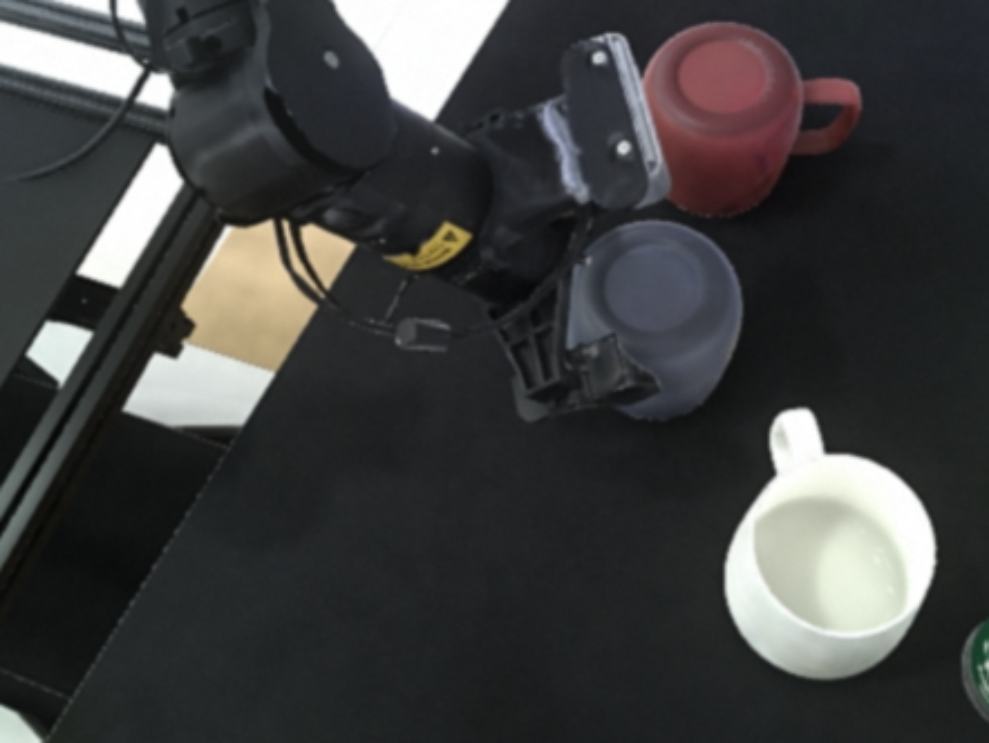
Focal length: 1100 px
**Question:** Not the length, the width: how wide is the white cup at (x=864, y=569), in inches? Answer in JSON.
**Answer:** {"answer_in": 3.4}

